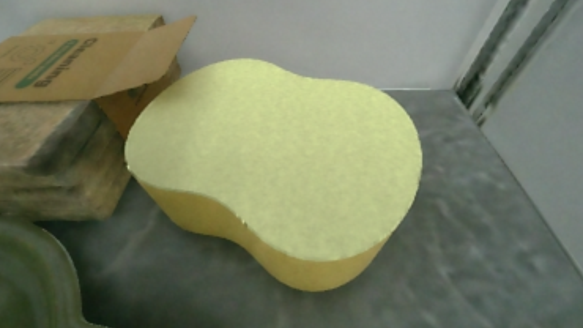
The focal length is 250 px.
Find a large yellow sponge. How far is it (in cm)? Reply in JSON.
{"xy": [353, 178], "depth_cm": 9.8}
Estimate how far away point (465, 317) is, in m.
0.105
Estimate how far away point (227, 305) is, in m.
0.112
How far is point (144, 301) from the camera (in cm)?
11.5
